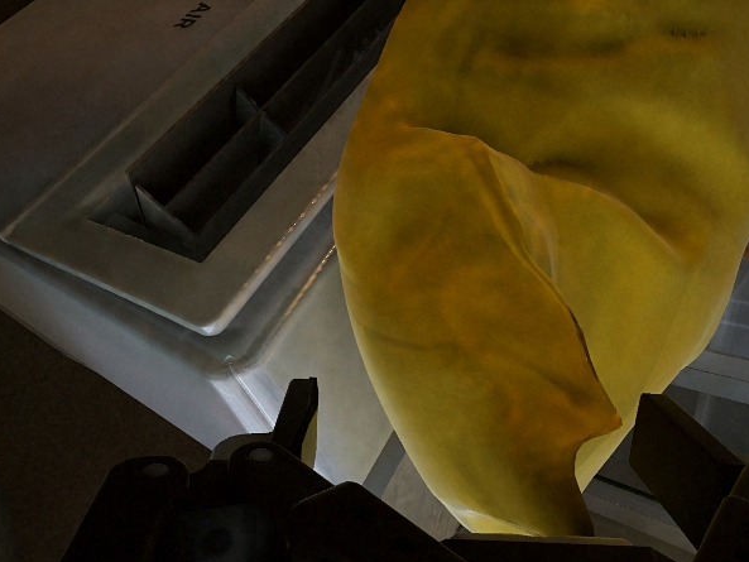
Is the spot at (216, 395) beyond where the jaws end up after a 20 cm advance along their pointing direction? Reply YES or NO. NO
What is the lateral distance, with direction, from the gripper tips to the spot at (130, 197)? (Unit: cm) Left: 16.6 cm
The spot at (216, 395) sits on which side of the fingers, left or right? Left
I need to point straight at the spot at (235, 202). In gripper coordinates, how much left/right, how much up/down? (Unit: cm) Left: 10.2 cm, up: 3.6 cm
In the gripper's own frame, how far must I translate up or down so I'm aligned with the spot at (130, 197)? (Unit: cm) Up: 3.7 cm
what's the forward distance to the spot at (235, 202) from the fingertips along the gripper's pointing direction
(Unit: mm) Around 162 mm
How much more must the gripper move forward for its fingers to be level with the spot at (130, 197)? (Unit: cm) Around 18.1 cm
